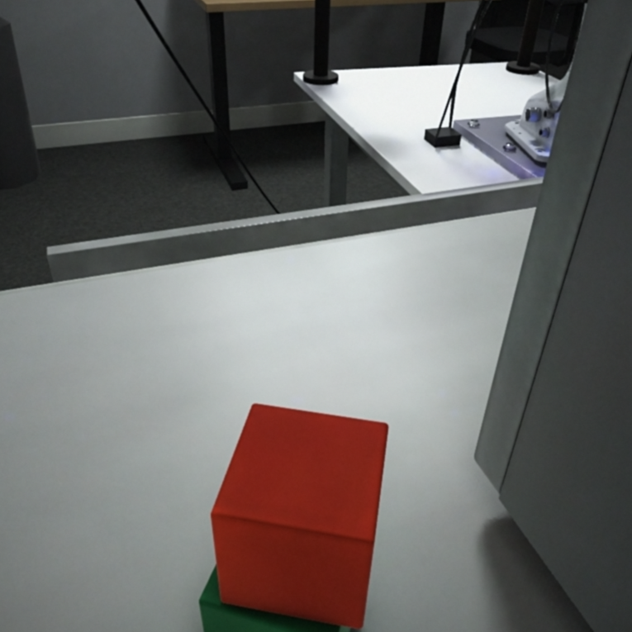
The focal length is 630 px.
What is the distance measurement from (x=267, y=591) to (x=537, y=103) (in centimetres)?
101.1

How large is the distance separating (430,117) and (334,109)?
18.9cm

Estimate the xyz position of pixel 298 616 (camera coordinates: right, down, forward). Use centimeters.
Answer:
(-0.6, 10.1, 21.1)

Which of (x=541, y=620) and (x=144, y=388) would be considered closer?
(x=541, y=620)

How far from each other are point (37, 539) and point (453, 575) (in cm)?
19.1

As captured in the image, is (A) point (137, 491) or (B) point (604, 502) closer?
(B) point (604, 502)

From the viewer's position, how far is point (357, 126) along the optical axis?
3.829 ft

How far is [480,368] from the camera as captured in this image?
1.302ft

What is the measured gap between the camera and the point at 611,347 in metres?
0.203

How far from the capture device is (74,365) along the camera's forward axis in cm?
38.9

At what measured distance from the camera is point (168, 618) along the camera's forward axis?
0.263 metres

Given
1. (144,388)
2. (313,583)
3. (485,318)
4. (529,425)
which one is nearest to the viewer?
(313,583)

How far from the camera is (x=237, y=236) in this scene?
2.220 ft

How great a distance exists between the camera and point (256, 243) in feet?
2.263

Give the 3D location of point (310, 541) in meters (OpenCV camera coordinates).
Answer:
(-0.002, 0.067, 0.185)

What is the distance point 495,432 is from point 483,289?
20.6 centimetres

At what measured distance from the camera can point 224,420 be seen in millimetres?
354
